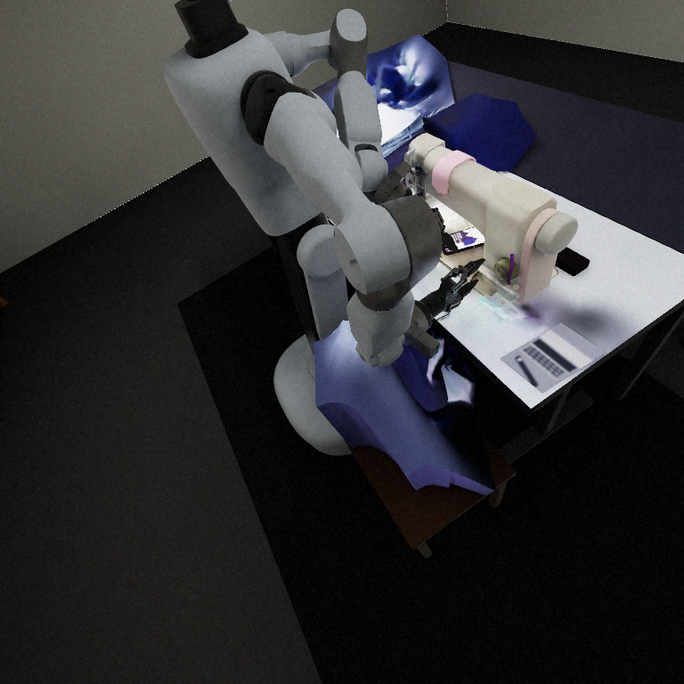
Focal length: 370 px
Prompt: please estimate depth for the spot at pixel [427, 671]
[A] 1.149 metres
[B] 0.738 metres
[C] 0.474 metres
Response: A

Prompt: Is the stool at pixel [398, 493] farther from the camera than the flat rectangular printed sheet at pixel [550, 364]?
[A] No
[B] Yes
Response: B

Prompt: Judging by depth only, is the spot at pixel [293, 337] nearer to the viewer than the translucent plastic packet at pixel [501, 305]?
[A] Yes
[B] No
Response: B

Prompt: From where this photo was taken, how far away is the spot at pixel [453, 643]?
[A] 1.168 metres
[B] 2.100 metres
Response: A

